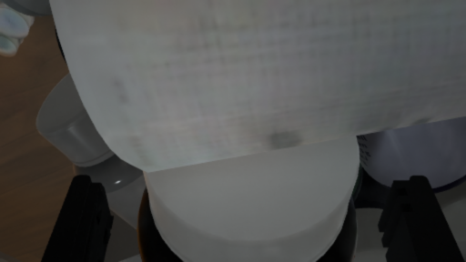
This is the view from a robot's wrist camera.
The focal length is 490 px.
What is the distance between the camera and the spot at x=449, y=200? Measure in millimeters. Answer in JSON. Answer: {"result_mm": 188}
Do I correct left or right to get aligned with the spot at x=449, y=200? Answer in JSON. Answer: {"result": "right"}
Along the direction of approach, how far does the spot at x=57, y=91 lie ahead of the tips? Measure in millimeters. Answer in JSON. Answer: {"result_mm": 80}
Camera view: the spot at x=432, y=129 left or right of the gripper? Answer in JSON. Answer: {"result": "right"}
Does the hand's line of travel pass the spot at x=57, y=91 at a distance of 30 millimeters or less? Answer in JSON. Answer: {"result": false}
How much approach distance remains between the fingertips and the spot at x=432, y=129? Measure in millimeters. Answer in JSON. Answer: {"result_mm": 44}
